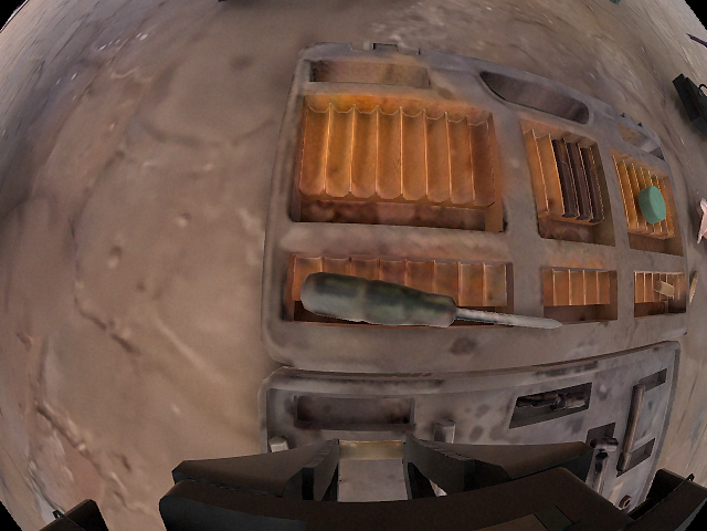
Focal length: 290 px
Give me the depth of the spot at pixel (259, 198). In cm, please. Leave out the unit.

16.8

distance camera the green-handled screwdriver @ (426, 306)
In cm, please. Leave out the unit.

12.1

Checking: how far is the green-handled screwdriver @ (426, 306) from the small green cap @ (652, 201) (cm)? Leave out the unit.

20.7

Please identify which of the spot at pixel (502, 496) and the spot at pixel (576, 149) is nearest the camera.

spot at pixel (502, 496)

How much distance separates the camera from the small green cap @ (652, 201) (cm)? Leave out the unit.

13.5

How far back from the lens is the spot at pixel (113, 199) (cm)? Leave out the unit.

16.9

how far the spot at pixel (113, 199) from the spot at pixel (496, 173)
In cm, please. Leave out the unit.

26.8

